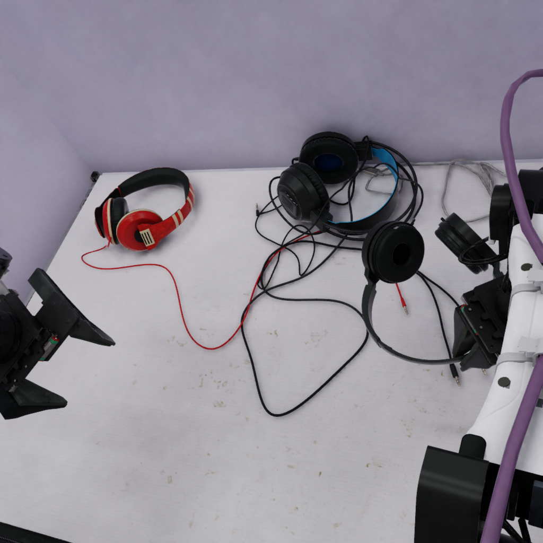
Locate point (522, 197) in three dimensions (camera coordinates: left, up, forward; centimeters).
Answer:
(-15.7, 4.6, 36.5)

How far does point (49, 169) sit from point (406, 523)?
947 millimetres

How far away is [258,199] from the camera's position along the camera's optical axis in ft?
3.575

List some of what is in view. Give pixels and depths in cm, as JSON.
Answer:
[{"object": "black headphones", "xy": [390, 239], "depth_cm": 66.2}]

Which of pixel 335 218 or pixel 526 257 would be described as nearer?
pixel 526 257

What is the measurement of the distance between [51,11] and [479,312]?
2.668 feet

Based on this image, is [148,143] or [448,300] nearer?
[448,300]

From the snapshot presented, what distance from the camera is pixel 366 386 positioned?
0.806 metres

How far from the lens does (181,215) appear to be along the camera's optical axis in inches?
42.36

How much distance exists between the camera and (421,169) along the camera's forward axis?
1007mm

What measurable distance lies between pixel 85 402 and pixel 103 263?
289mm

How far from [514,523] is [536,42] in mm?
608

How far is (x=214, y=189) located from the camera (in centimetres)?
114.5

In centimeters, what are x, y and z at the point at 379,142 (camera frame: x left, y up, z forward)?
(-18.7, 22.3, 100.8)

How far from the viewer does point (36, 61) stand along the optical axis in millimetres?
1059

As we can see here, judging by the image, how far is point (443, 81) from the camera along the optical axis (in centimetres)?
86.8

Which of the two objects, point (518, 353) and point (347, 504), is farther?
point (347, 504)

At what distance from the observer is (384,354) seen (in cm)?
82.6
